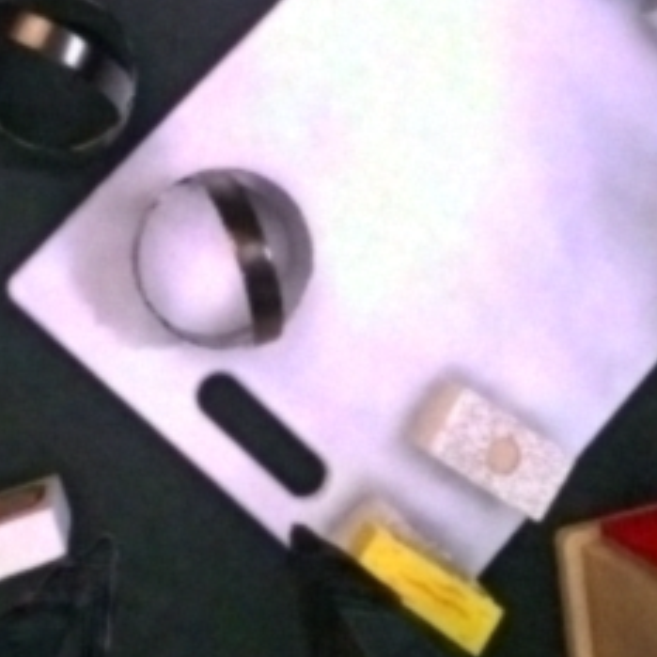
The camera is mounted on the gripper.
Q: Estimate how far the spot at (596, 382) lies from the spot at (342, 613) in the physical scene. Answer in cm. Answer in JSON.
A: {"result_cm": 29.2}
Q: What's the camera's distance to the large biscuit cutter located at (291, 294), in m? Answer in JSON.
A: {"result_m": 0.277}
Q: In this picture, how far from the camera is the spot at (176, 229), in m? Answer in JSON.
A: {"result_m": 0.272}
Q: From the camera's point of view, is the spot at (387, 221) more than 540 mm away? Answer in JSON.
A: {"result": false}
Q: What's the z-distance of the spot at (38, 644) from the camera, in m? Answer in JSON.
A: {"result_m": 0.091}
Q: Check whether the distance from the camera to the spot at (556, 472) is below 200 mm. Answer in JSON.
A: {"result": false}
